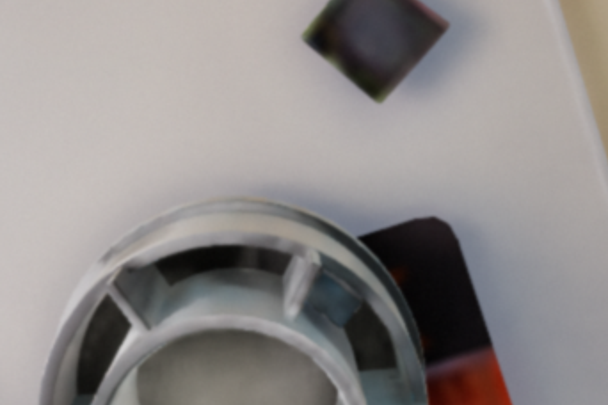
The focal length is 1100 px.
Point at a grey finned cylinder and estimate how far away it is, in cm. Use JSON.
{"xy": [288, 359], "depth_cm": 14.8}
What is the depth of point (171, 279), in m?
0.14
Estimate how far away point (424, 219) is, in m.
0.15
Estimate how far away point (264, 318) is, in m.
0.12
